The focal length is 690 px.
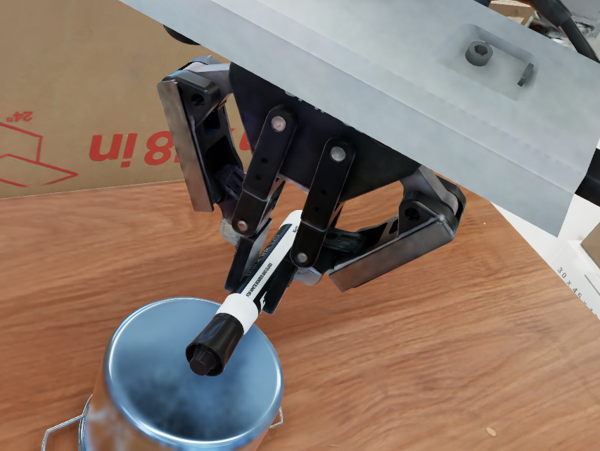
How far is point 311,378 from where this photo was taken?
0.445m

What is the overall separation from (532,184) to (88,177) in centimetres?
40.6

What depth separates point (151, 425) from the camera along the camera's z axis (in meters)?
0.307

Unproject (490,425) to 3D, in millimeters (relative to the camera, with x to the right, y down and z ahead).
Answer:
(129, 135, 468)

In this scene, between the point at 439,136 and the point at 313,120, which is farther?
the point at 313,120

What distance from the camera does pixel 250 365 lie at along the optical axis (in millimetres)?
349

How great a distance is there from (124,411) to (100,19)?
0.232 meters

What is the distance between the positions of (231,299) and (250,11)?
18.2 centimetres

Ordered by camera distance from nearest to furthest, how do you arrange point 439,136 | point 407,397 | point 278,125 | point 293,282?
point 439,136 → point 278,125 → point 407,397 → point 293,282

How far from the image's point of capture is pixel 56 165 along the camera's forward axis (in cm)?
47.7

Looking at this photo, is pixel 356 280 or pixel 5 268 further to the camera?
pixel 5 268

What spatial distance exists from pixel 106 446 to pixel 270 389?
0.083 metres

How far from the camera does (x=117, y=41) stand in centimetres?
42.8

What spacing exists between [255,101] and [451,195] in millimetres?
86

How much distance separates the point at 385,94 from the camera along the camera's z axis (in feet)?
0.497

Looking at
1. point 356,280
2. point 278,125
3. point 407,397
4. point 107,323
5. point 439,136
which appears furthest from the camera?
point 407,397

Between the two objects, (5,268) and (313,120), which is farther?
(5,268)

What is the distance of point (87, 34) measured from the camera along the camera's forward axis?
16.25 inches

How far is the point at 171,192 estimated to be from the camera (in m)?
0.527

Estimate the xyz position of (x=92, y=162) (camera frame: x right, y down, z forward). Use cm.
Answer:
(-14.8, -4.5, 49.2)

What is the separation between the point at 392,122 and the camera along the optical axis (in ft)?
0.516

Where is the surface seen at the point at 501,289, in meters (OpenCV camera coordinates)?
(0.168, 0.053, 0.581)

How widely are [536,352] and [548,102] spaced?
0.425m
